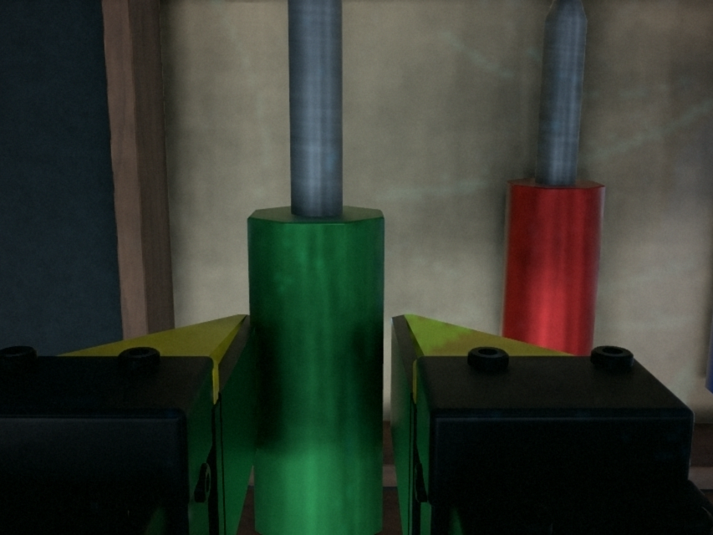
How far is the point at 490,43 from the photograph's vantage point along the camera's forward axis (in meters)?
0.161

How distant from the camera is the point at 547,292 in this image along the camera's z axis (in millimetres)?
154

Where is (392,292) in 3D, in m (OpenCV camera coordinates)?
(0.008, 0.006, 0.173)

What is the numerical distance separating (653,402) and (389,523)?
0.315 ft

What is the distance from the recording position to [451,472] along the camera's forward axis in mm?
63

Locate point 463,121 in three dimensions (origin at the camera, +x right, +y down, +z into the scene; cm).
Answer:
(2.2, -3.0, 16.5)

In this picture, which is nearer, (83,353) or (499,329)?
(83,353)

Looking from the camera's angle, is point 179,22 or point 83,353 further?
point 179,22

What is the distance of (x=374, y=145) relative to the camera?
0.544ft

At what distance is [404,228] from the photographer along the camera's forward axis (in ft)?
0.557

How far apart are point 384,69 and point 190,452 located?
0.375ft

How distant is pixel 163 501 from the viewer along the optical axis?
62 millimetres

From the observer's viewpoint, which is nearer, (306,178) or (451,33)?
(306,178)

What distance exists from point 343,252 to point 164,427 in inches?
1.63

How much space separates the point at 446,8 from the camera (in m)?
0.160

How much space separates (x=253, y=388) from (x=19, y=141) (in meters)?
0.099

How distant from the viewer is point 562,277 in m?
0.153
